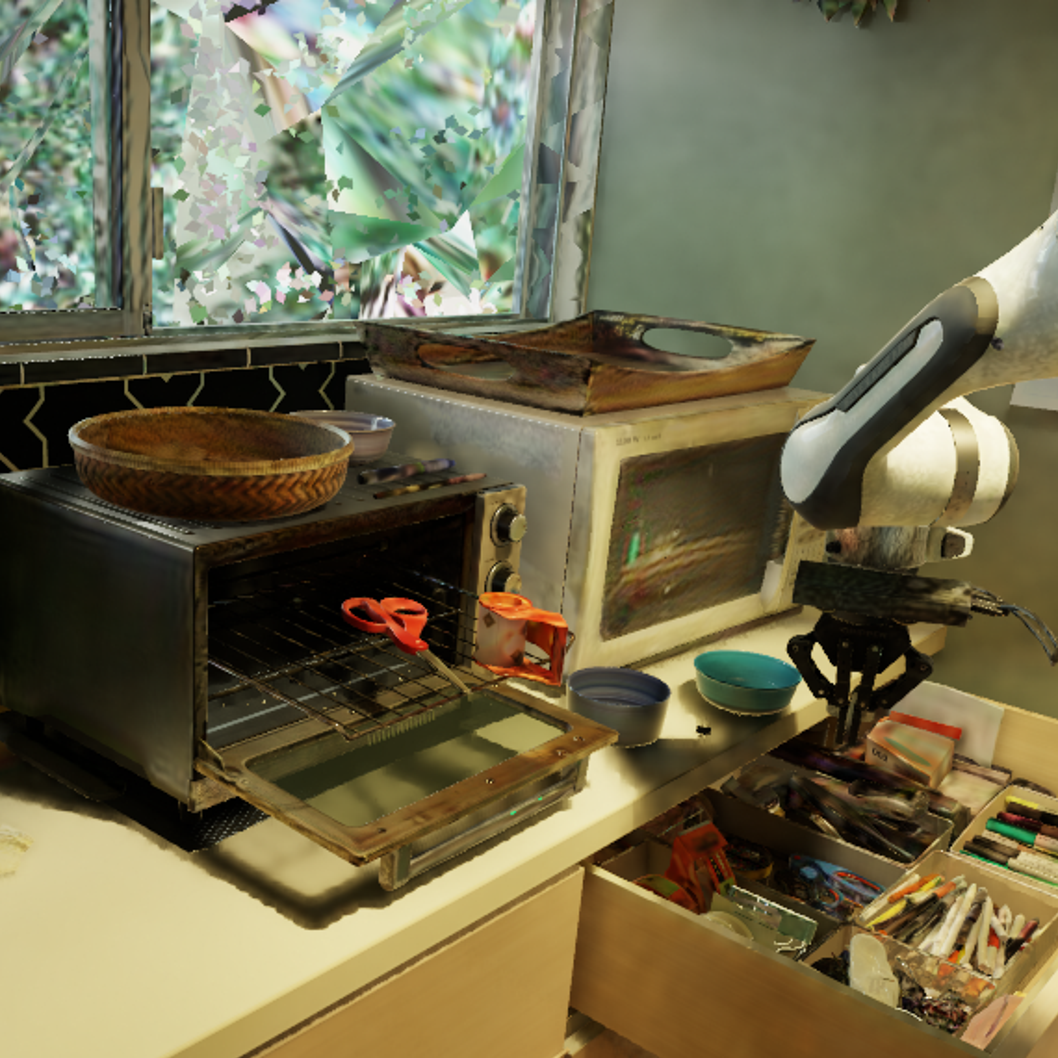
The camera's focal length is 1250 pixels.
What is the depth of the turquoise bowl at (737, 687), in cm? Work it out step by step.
Actual size ≈ 10.5 cm
Edges: (696, 673), (794, 693)
Size in the image = √((794 - 696)² + (693 - 673)²) = 100 px
Depth = focal length · actual size / size in the image = 1250 · 10.5 / 100 = 131.2 cm
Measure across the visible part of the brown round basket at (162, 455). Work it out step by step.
Actual size ≈ 22.9 cm
Edges: (76, 464), (346, 464)
Size in the image = 346 - 76 = 270 px
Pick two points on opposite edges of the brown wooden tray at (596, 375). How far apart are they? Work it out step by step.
Actual size ≈ 56.7 cm
Edges: (373, 372), (807, 355)
Size in the image = √((807 - 373)² + (372 - 355)²) = 434 px
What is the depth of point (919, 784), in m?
1.539
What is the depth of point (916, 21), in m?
1.582
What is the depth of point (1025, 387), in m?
1.556
